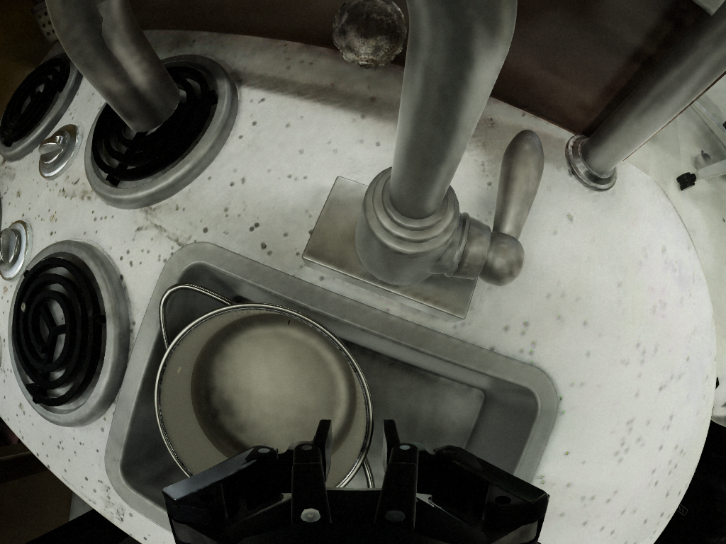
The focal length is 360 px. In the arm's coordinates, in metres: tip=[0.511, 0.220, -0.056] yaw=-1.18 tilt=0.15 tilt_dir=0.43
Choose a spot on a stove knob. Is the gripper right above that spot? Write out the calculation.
Stove knob: at (61, 144)
Spot straight below the gripper: (357, 428)
Offset right in the image ≈ -0.245 m
Offset up in the image ≈ 0.197 m
Image right, in the arm's axes = (cos(yaw), sin(yaw)) = (cos(-1.18), sin(-1.18)) = (0.381, -0.925)
Image up, in the arm's axes = (-sin(yaw), cos(yaw)) = (0.925, 0.381)
Move = offset right × image right + offset up × image up = -0.245 × (0.381, -0.925) + 0.197 × (0.925, 0.381) = (0.089, 0.302) m
Goal = tip + move = (0.511, 0.220) + (0.089, 0.302) = (0.600, 0.522) m
Distance to move = √(0.089² + 0.302²) = 0.315 m
Lined up (within 0.02 m)? 0.315 ≥ 0.02, so no
